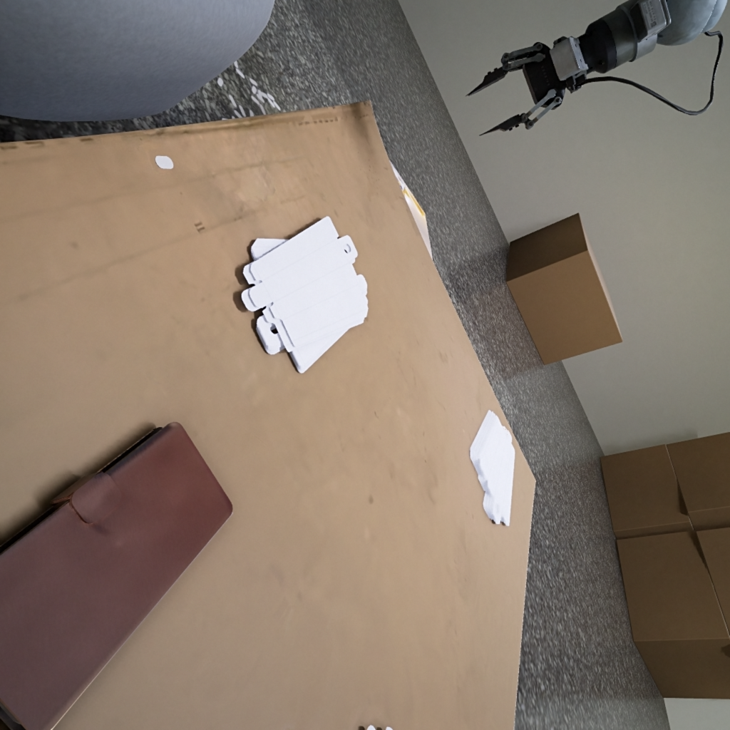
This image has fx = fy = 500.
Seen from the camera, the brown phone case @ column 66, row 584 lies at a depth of 0.265 meters.
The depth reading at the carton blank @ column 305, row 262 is 0.577 meters.
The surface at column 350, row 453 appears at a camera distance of 0.562 meters.
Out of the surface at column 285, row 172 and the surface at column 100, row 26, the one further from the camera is the surface at column 285, row 172.
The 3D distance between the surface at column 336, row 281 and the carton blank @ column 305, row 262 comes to 0.060 meters.
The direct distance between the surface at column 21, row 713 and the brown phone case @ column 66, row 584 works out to 0.056 meters.
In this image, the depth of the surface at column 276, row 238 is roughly 0.562 meters.
